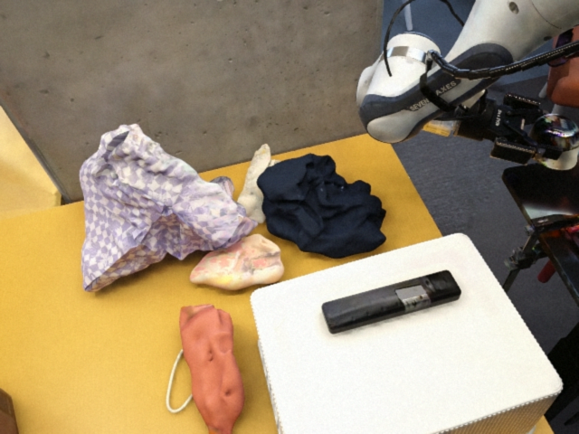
depth of the salmon-red crumpled fabric at x=213, y=349: 78.4 centimeters
distance from the dark navy clothing at x=295, y=200 to the black rectangular case at x=373, y=306: 30.7 centimeters
the salmon-red crumpled fabric at x=213, y=349 distance from the peach cloth at x=227, y=266: 17.6 centimeters
